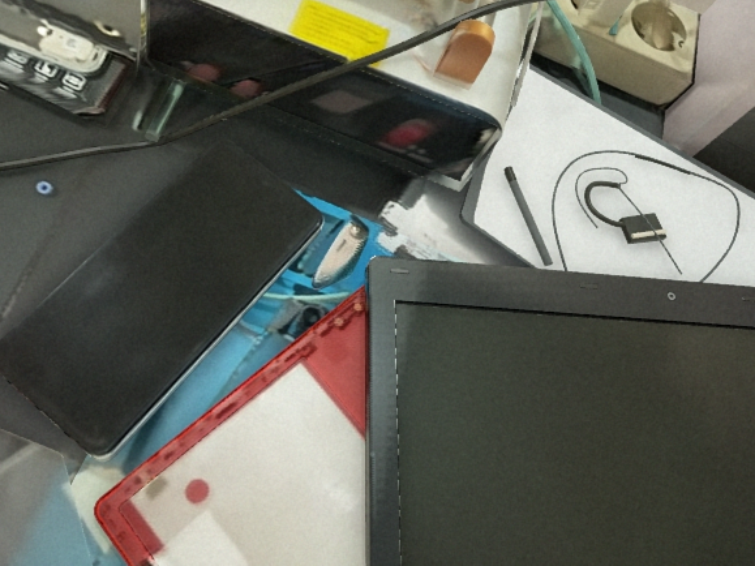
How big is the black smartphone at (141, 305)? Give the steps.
Real size ≈ 16.7 cm
Edge pixels: (43, 413), (267, 169)
Size in the image = sqrt((267 - 43)^2 + (413 - 169)^2) = 331 px
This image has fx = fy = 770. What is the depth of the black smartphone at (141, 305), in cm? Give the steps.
Distance from the camera = focal length * real size / size in the image = 770 * 16.7 / 331 = 38.8 cm
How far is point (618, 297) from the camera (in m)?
0.410
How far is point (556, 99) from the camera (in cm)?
48.4
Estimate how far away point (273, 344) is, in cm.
38.8
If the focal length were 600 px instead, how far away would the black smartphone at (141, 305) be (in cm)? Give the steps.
Distance from the camera = focal length * real size / size in the image = 600 * 16.7 / 331 = 30.3 cm
